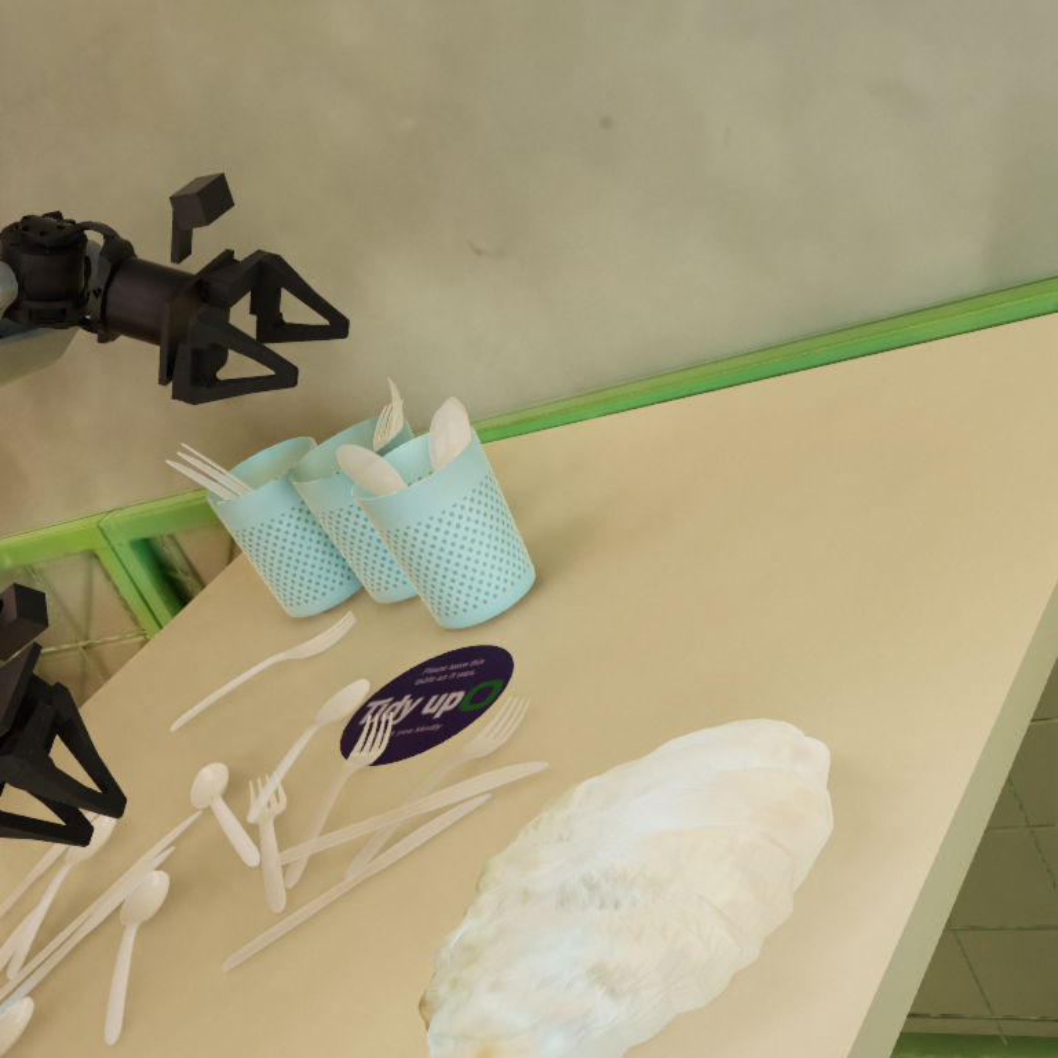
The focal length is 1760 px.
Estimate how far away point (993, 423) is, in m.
1.071
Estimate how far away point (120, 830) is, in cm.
113.8
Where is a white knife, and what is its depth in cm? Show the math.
Pixel: (429, 802)
Edges: (270, 861), (539, 761)
Size in pixels = √((539 − 270)² + (861 − 761)²) = 287 px
Physical size ≈ 16.2 cm
Distance = focal length × physical size / size in pixels = 1760 × 16.2 / 287 = 99.3 cm
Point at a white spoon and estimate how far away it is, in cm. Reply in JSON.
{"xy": [376, 474], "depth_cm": 118.0}
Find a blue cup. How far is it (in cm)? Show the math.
Pixel: (422, 531)
Edges: (404, 443), (491, 618)
Size in pixels = √((491 − 404)² + (618 − 443)²) = 195 px
Physical size ≈ 13.7 cm
Distance = focal length × physical size / size in pixels = 1760 × 13.7 / 195 = 123.7 cm
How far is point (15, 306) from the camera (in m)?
1.267
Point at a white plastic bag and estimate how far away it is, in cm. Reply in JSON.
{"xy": [672, 824], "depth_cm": 75.2}
